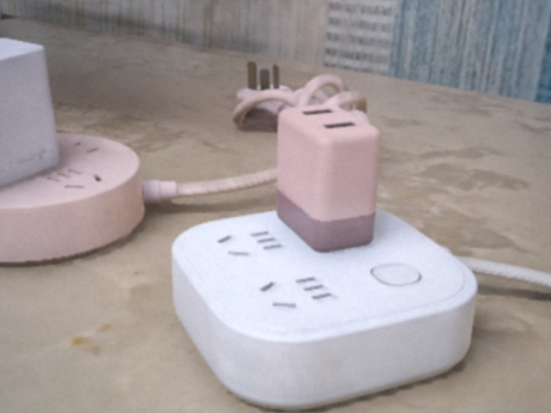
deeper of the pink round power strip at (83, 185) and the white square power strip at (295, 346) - The pink round power strip
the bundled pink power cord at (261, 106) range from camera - 0.529 m
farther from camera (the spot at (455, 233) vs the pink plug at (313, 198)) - The spot at (455, 233)
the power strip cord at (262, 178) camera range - 0.414 m
